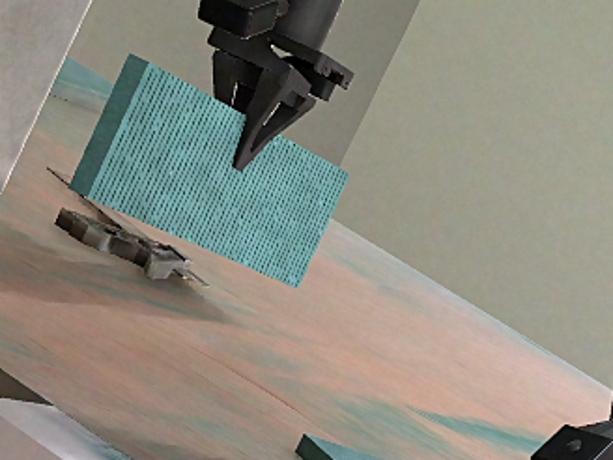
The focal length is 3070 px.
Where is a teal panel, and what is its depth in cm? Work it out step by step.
Pixel: (152, 131)
Edges: (182, 239), (240, 112)
Size in the image = sqrt((240 - 182)^2 + (239 - 112)^2) = 140 px
Physical size ≈ 10.1 cm
Depth = focal length * physical size / size in the image = 3070 * 10.1 / 140 = 221.5 cm
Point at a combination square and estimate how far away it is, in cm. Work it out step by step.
Pixel: (98, 236)
Edges: (62, 207), (209, 284)
Size in the image = sqrt((209 - 62)^2 + (284 - 207)^2) = 166 px
Physical size ≈ 13.2 cm
Depth = focal length * physical size / size in the image = 3070 * 13.2 / 166 = 244.1 cm
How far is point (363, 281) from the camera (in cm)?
302.7
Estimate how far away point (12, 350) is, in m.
2.017
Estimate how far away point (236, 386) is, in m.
2.261
